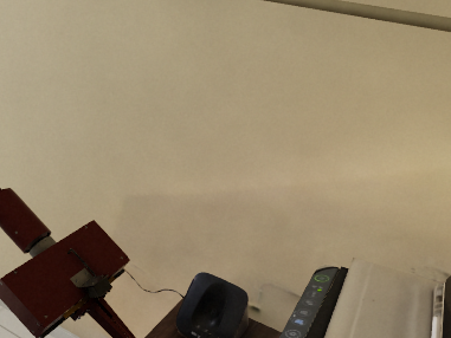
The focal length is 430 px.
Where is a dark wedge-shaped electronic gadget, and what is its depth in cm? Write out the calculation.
Position in the image: (220, 304)
Edge pixels: (183, 299), (247, 328)
Span in pixels = sqrt((247 - 183)**2 + (328 - 299)**2) = 70 px
Physical span ~ 11.8 cm
Depth = focal length * physical span / span in pixels = 430 * 11.8 / 70 = 72.5 cm
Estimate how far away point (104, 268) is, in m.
0.603
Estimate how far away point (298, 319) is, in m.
0.507
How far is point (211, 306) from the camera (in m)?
0.712
